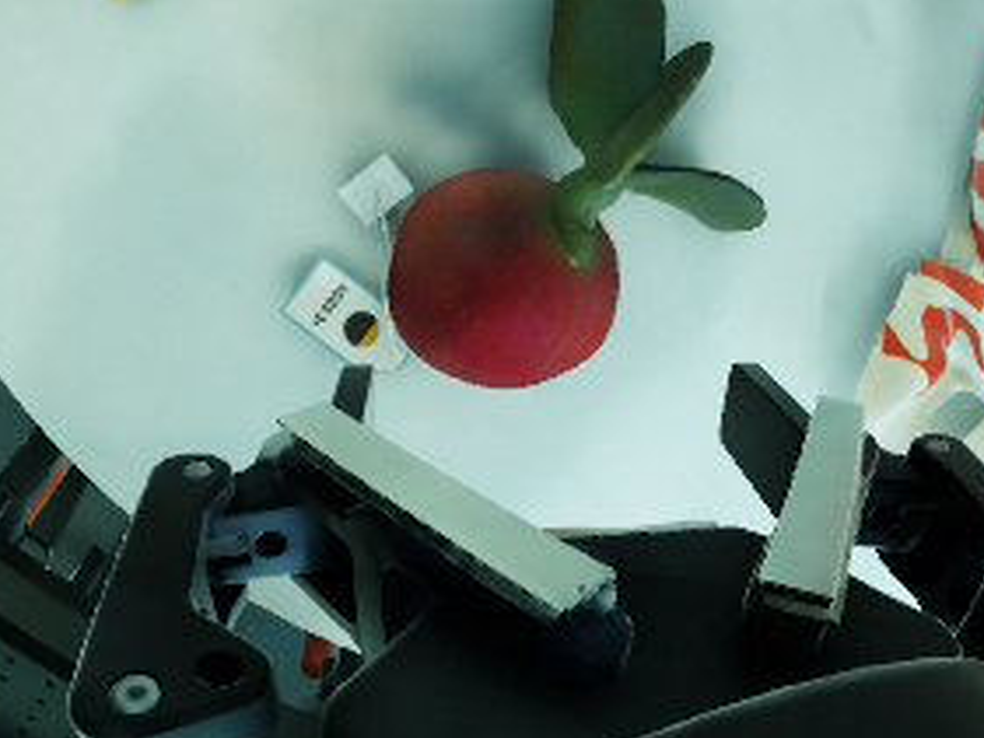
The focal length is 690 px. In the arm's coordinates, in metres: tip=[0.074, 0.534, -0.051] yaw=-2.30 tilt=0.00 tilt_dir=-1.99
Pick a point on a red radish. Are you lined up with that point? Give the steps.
Red radish: at (523, 288)
Spot straight below the gripper: (525, 318)
Error right in the picture: about -0.001 m
Error up in the picture: about 0.009 m
Picture right, in the arm's axes = (cos(yaw), sin(yaw)) = (cos(-2.30), sin(-2.30)) = (-0.666, -0.746)
Picture up, in the arm's axes = (-sin(yaw), cos(yaw)) = (0.746, -0.666)
Move = error right * picture right + error up * picture up = -0.001 * (-0.666, -0.746) + 0.009 * (0.746, -0.666) = (0.007, -0.005) m
Goal = tip + move = (0.074, 0.534) + (0.007, -0.005) = (0.081, 0.529) m
Length of the move = sqrt(0.007^2 + (-0.005)^2) = 0.009 m
Lined up (within 0.02 m)? 0.009 < 0.02, so yes
